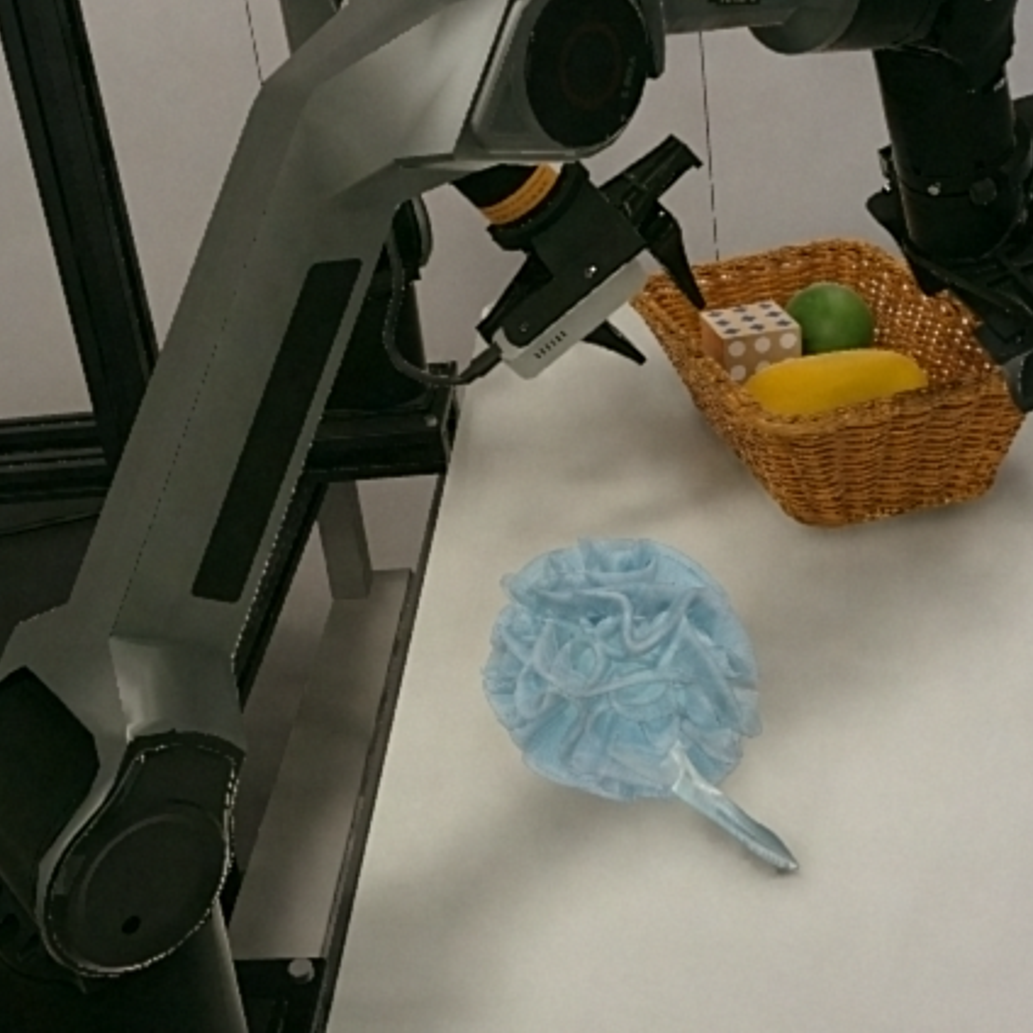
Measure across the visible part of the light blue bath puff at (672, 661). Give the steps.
Physical size ~ 11.1 cm
Endpoints: (620, 801), (706, 571)
Size in the image = sqrt((706 - 620)**2 + (801 - 571)**2) = 246 px
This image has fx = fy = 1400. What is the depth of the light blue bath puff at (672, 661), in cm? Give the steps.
Distance from the camera = focal length * physical size / size in the image = 1400 * 11.1 / 246 = 63.2 cm
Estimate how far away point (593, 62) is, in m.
0.449
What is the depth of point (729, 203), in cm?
128.8
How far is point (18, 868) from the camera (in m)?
0.410
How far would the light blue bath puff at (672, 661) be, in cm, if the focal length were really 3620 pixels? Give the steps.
Distance from the camera = focal length * physical size / size in the image = 3620 * 11.1 / 246 = 163.3 cm
